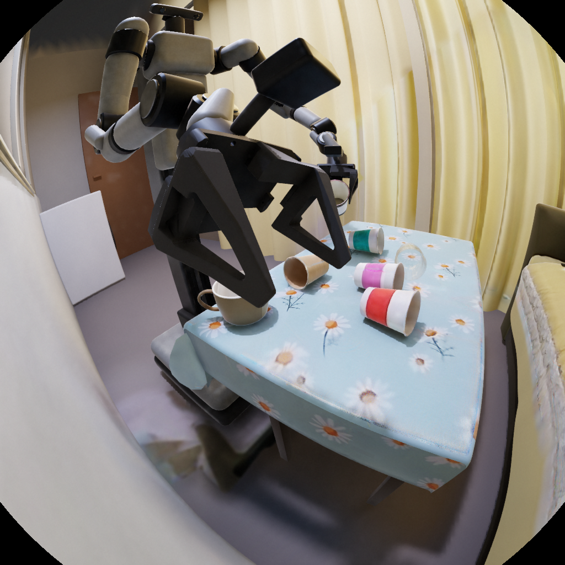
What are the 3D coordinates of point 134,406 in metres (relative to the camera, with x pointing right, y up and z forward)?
(-0.616, -0.517, 0.806)

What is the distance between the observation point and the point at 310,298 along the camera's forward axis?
509 millimetres

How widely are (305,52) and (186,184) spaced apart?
9.7 cm

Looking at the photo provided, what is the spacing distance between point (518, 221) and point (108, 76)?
168.4 centimetres

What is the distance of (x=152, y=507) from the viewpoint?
0.249 meters

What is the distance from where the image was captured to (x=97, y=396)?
55.9 centimetres

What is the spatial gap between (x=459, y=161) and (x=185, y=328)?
57.19 inches

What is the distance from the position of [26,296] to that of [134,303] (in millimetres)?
1369

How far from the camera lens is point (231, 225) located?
0.348 feet

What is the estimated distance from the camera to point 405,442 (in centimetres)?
22.1

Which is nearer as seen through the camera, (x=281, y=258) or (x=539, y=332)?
(x=539, y=332)

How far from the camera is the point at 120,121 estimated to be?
0.803ft

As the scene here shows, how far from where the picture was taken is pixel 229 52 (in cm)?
49.2

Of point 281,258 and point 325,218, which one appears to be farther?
point 281,258

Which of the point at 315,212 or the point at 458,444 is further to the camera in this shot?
the point at 315,212

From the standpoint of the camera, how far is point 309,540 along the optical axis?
0.386 m

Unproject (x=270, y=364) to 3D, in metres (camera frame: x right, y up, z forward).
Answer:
(-0.018, -0.122, 0.354)
